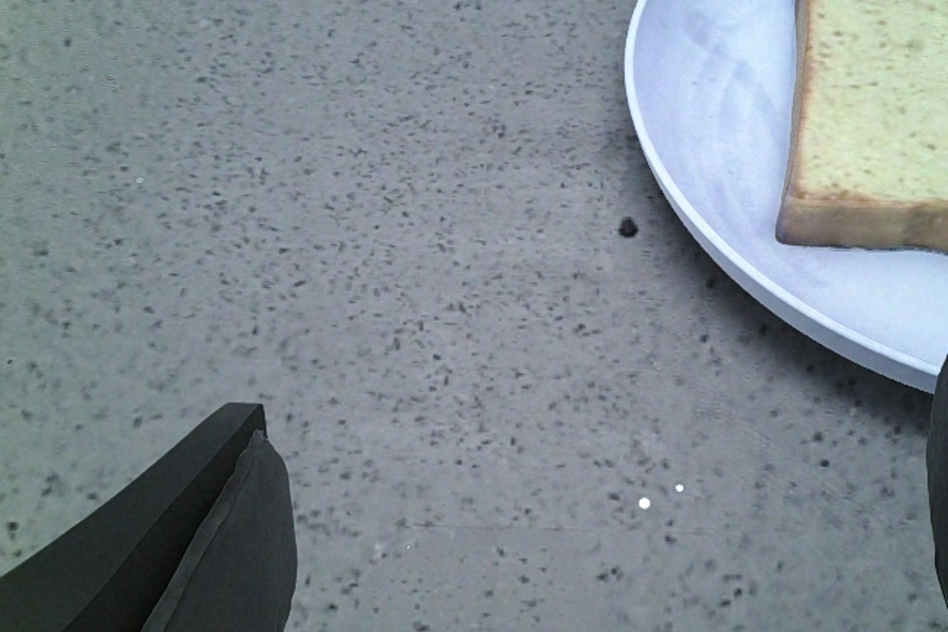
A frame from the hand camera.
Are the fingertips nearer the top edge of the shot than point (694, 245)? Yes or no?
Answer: No.
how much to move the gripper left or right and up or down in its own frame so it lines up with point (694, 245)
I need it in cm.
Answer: Move the gripper 3.2 cm to the right and 5.2 cm down.
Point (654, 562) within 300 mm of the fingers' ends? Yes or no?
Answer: yes
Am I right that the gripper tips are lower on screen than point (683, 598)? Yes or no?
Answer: No.
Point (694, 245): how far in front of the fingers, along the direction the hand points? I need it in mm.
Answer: Approximately 195 mm.
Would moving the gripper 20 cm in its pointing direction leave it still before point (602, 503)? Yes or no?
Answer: no
